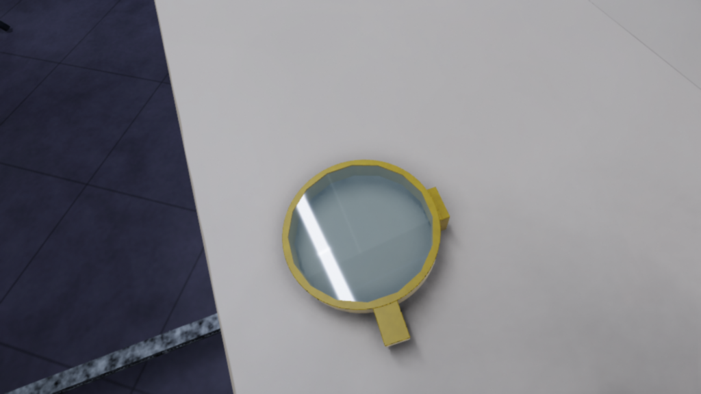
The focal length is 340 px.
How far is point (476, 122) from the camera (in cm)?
26.5
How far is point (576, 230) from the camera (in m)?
0.220
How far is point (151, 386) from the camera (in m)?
0.871
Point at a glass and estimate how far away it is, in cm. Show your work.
Pixel: (349, 210)
Edge pixels: (284, 220), (431, 269)
Span in pixels = √((431 - 284)² + (269 - 220)²) = 155 px
Actual span ≈ 9.3 cm
Distance from the camera = focal length · actual span / span in pixels = 340 · 9.3 / 155 = 20.4 cm
